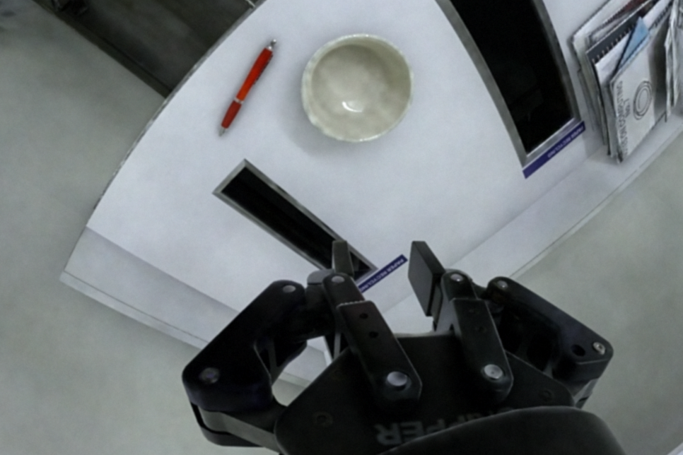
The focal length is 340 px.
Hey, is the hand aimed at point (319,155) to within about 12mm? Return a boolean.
false

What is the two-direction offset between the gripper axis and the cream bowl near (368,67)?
33mm to the right, 121mm up

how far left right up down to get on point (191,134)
190mm to the left, 42mm up

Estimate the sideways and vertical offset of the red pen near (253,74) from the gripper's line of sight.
103mm to the left, 111mm up

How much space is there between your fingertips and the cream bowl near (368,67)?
~310mm

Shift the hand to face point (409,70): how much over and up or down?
73mm to the right, 116mm up

